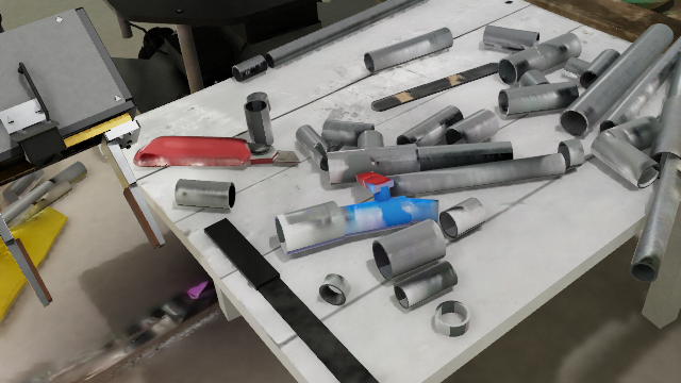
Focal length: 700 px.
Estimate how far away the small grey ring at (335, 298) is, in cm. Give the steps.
Real span ≈ 2.3 cm
Opposite edges: (322, 283), (347, 295)
Apparent span = √((347 - 322)² + (295 - 283)²) = 28 px
Depth = focal length × real span / apparent span = 700 × 2.3 / 28 = 57.5 cm
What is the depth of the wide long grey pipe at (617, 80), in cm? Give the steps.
Real span ≈ 3.3 cm
Opposite edges: (606, 69), (627, 90)
Apparent span = √((627 - 606)² + (90 - 69)²) = 30 px
Depth = focal length × real span / apparent span = 700 × 3.3 / 30 = 77.0 cm
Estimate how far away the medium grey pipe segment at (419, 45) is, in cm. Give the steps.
Real span ≈ 11.7 cm
Opposite edges: (365, 64), (452, 35)
Apparent span = √((452 - 365)² + (64 - 35)²) = 92 px
Depth = focal length × real span / apparent span = 700 × 11.7 / 92 = 89.0 cm
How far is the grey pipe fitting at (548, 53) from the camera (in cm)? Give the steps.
Real span ≈ 10.6 cm
Opposite edges: (499, 75), (579, 41)
Apparent span = √((579 - 499)² + (75 - 41)²) = 87 px
Depth = focal length × real span / apparent span = 700 × 10.6 / 87 = 85.3 cm
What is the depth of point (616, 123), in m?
0.71
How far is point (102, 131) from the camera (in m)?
0.48
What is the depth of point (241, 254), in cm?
61.4
